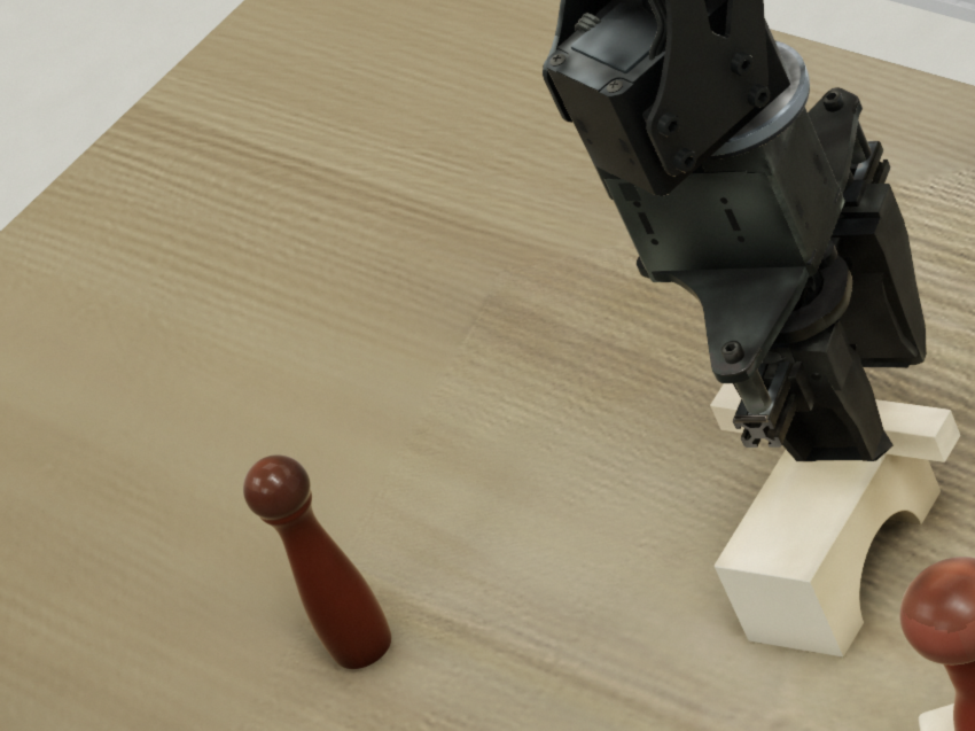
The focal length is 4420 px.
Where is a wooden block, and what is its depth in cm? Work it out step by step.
Position in the image: (789, 527)
Opposite edges: (753, 500), (863, 565)
Apparent size = sqrt((863 - 753)^2 + (565 - 500)^2) = 128 px
True size: about 3.4 cm
Distance from the camera = focal length * true size / apparent size = 4420 * 3.4 / 128 = 117.4 cm
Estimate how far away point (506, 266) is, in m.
1.311
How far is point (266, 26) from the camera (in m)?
1.445
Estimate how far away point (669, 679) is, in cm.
116.1
